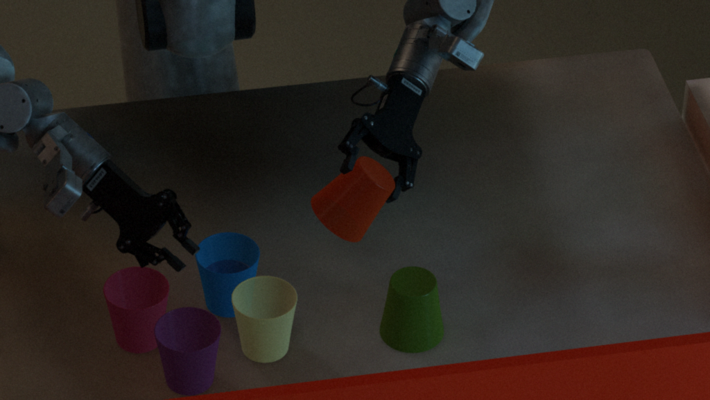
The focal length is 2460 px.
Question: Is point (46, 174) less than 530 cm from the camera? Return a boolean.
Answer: true

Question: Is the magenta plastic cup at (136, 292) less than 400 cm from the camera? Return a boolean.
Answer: true

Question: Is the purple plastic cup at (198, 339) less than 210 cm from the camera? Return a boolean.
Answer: false

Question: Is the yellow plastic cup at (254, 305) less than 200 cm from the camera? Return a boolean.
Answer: false

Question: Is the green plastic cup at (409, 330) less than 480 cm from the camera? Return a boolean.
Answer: true

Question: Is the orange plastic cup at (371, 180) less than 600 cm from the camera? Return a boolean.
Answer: true

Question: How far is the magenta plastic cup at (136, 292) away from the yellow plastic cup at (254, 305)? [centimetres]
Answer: roughly 14 cm

